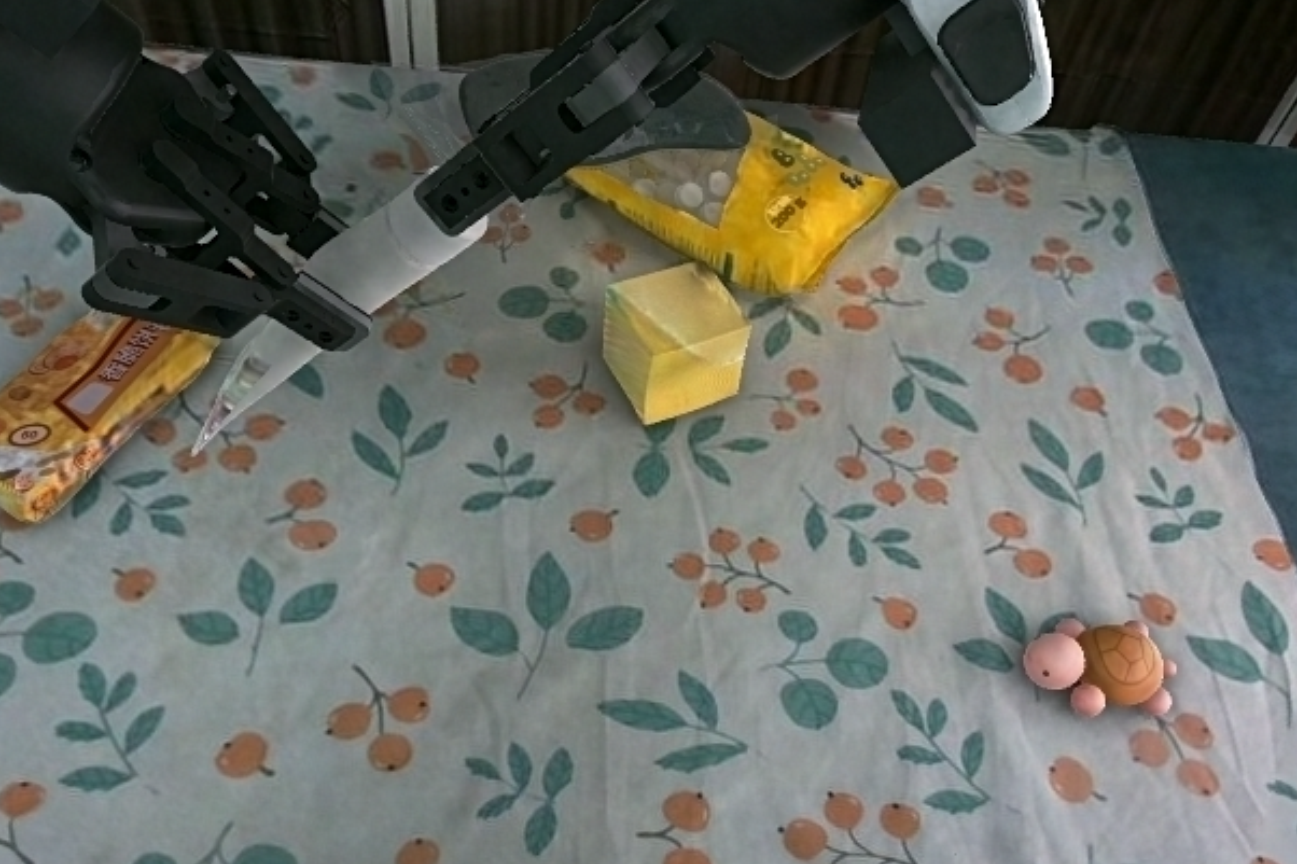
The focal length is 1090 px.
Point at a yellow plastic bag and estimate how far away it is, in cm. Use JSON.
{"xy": [787, 203], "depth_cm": 80.1}
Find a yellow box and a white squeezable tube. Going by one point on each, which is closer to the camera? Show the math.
Yellow box: at (651, 322), depth ~ 67.7 cm
White squeezable tube: at (360, 261), depth ~ 43.4 cm
Depths: 43.4 < 67.7
Closer to the camera: white squeezable tube
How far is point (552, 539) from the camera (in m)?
0.651
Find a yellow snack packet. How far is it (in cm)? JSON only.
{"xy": [115, 380], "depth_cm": 67.3}
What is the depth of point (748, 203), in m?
0.794
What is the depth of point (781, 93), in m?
1.220
